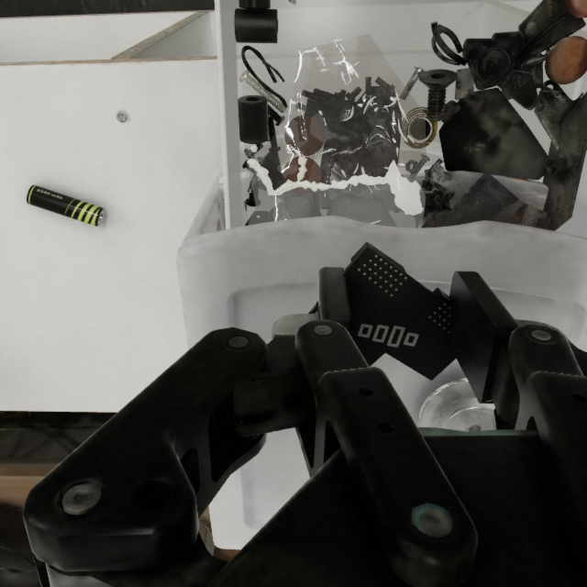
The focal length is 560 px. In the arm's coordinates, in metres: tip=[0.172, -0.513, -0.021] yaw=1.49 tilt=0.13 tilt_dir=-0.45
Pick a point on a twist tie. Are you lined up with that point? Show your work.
Twist tie: pixel (243, 53)
Where the gripper would land: (376, 203)
Offset right in the picture ≈ -0.058 m
Offset up in the picture ≈ 0.050 m
Picture right, in the arm's axes = (cos(yaw), sin(yaw)) = (cos(1.49), sin(1.49)) = (0.081, 0.997)
Picture up, in the arm's axes = (-sin(yaw), cos(yaw)) = (-0.997, 0.081)
Move = offset right × picture right + offset up × picture up = -0.058 × (0.081, 0.997) + 0.050 × (-0.997, 0.081) = (-0.055, -0.054) m
New position = tip + move = (0.172, -0.513) + (-0.055, -0.054) = (0.117, -0.567) m
Distance to move = √((-0.055)² + (-0.054)²) = 0.077 m
Lined up (within 0.02 m)? 0.077 ≥ 0.02, so no
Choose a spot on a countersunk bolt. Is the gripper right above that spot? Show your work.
Countersunk bolt: pixel (444, 79)
Where the gripper would land: (376, 203)
Offset right in the picture ≈ 0.023 m
Offset up in the picture ≈ 0.045 m
Picture right, in the arm's axes = (cos(yaw), sin(yaw)) = (cos(1.49), sin(1.49)) = (0.081, 0.997)
Picture up, in the arm's axes = (-sin(yaw), cos(yaw)) = (-0.997, 0.081)
Move = offset right × picture right + offset up × picture up = 0.023 × (0.081, 0.997) + 0.045 × (-0.997, 0.081) = (-0.043, 0.027) m
New position = tip + move = (0.172, -0.513) + (-0.043, 0.027) = (0.129, -0.486) m
Distance to move = √((-0.043)² + 0.027²) = 0.051 m
Lined up (within 0.02 m)? 0.051 ≥ 0.02, so no
